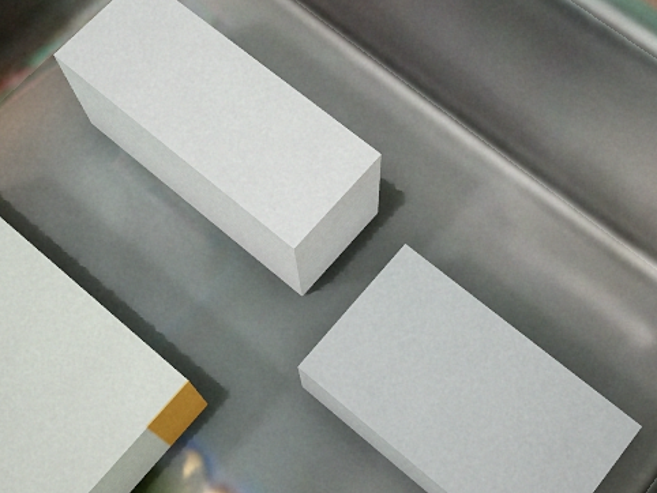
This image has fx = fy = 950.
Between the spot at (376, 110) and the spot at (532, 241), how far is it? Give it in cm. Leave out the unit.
6.6
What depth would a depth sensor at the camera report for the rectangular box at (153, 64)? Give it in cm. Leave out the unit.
27.0
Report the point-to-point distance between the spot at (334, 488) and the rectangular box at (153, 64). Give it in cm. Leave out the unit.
13.1
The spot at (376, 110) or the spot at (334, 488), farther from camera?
spot at (376, 110)
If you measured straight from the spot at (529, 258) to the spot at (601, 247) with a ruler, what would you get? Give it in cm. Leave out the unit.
2.3
